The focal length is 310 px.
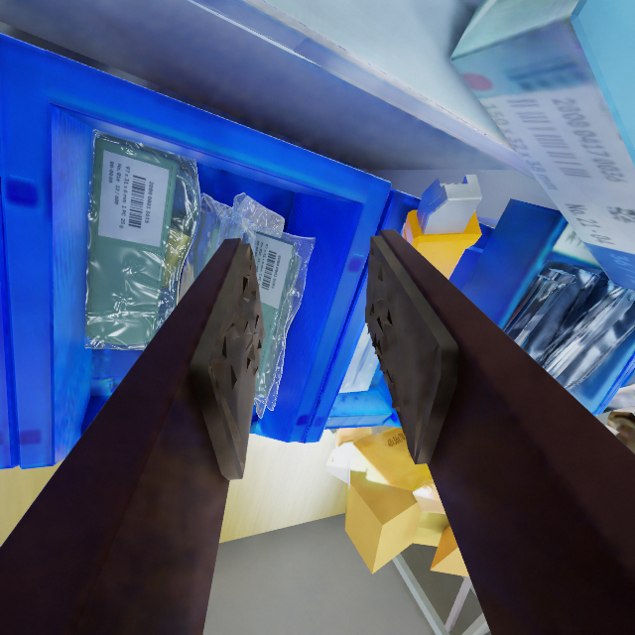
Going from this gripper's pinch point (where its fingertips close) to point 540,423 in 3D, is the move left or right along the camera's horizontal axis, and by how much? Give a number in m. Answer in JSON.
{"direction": "right", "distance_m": 0.019}

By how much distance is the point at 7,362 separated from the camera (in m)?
0.10

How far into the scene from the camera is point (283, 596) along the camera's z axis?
1.48 m

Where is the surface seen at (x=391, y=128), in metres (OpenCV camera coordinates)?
(0.076, -0.195, 0.323)

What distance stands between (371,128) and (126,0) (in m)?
0.23

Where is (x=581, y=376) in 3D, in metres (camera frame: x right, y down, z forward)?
(0.171, 0.038, 0.203)

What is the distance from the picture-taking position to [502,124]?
3.78 inches

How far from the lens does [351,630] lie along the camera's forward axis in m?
1.43

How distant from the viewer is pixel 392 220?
0.451 ft

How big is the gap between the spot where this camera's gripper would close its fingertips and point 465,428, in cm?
4.6

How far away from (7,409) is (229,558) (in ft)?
6.25

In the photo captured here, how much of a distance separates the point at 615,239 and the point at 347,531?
1.45 meters

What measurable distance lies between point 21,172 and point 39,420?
3.38 inches

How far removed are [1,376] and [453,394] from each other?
0.14 m

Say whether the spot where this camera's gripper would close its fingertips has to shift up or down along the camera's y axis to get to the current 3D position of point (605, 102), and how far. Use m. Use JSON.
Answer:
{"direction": "up", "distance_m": 0.040}

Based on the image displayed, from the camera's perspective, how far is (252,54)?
0.822 ft

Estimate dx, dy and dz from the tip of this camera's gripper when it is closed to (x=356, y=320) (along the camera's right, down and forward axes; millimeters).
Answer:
(20, 9, 82)

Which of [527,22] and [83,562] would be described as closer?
[83,562]

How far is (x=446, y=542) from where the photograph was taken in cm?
107.4

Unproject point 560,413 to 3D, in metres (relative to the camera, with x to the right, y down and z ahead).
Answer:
(0.020, 0.008, 0.026)

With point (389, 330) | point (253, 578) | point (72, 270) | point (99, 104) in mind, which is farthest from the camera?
point (253, 578)

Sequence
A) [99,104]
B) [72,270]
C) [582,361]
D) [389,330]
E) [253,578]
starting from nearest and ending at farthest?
[389,330]
[99,104]
[72,270]
[582,361]
[253,578]

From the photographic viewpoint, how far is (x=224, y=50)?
0.26 metres

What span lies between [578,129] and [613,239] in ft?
0.22

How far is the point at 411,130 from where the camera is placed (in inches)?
12.27

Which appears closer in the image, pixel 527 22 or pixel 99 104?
pixel 527 22

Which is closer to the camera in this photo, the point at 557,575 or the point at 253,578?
the point at 557,575
